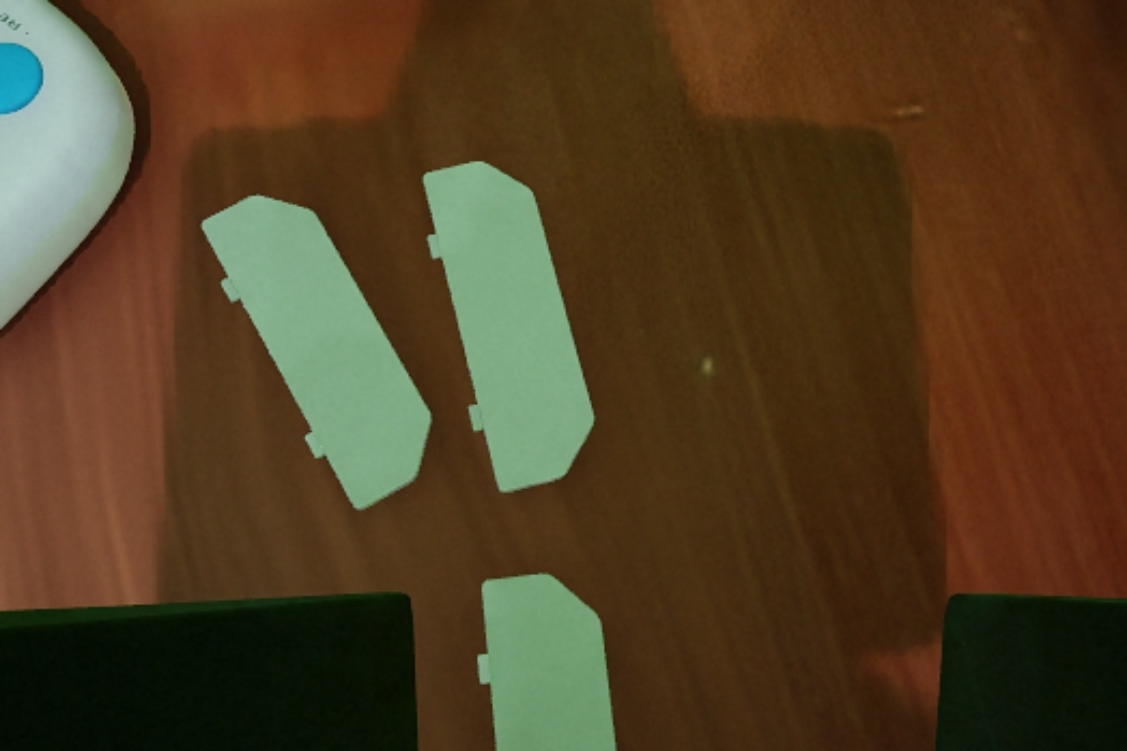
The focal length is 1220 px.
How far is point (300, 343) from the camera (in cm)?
18.0
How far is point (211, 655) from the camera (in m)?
0.042
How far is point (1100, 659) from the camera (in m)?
0.055
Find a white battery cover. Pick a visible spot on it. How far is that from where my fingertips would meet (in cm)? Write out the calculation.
Where the fingertips would meet: at (677, 692), depth ≈ 8.0 cm
White battery cover: at (538, 444), depth ≈ 17.6 cm
Ahead = object depth − fingertip depth = 17.6 − 8.0 = 9.6 cm
Right of the fingertips ≈ -1.4 cm
Down from the fingertips ≈ -1.2 cm
Straight-line distance = √(ahead² + right² + down²) = √(9.6² + (-1.4)² + (-1.2)²) = 9.8 cm
